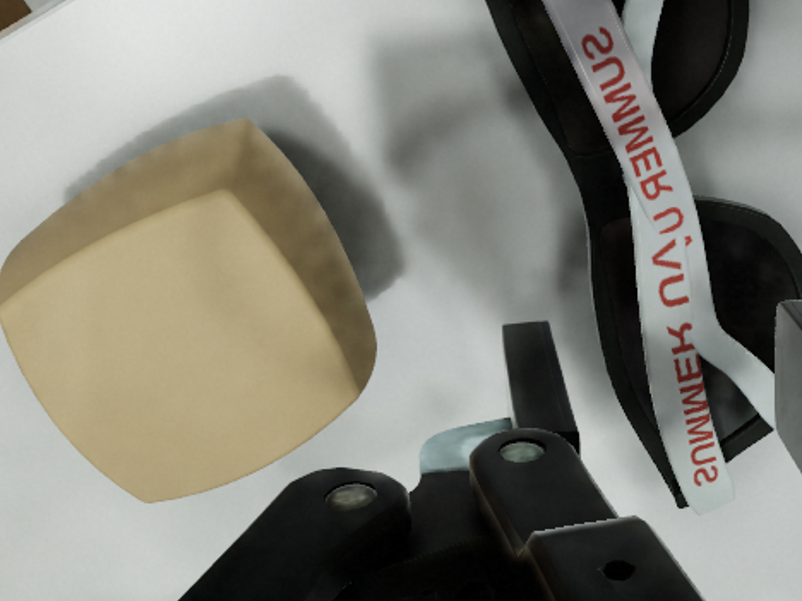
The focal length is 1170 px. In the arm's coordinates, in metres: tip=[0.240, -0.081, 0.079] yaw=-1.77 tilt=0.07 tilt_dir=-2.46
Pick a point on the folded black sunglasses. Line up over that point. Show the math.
Folded black sunglasses: pixel (691, 333)
Spot straight below the gripper: (568, 192)
Gap right in the picture: about 0.018 m
Gap up in the picture: about -0.021 m
Picture right, in the arm's axes = (cos(yaw), sin(yaw)) = (cos(-1.77), sin(-1.77)) = (-0.198, -0.980)
Picture up, in the arm's axes = (-sin(yaw), cos(yaw)) = (0.980, -0.198)
Move = gap right * picture right + gap up * picture up = 0.018 * (-0.198, -0.980) + (-0.021) * (0.980, -0.198) = (-0.024, -0.013) m
Target = tip + move = (0.240, -0.081) + (-0.024, -0.013) = (0.216, -0.094) m
Distance to move = sqrt((-0.024)^2 + (-0.013)^2) = 0.027 m
Lined up before moving (within 0.02 m)? 0.027 >= 0.02, so no
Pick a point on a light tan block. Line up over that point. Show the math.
Light tan block: pixel (148, 348)
Spot straight below the gripper: (568, 192)
Gap right in the picture: about -0.078 m
Gap up in the picture: about -0.001 m
Picture right, in the arm's axes = (cos(yaw), sin(yaw)) = (cos(-1.77), sin(-1.77)) = (-0.198, -0.980)
Picture up, in the arm's axes = (-sin(yaw), cos(yaw)) = (0.980, -0.198)
Move = gap right * picture right + gap up * picture up = -0.078 * (-0.198, -0.980) + (-0.001) * (0.980, -0.198) = (0.014, 0.077) m
Target = tip + move = (0.240, -0.081) + (0.014, 0.077) = (0.254, -0.004) m
Distance to move = sqrt(0.014^2 + 0.077^2) = 0.078 m
Lined up before moving (within 0.02 m)? 0.078 >= 0.02, so no
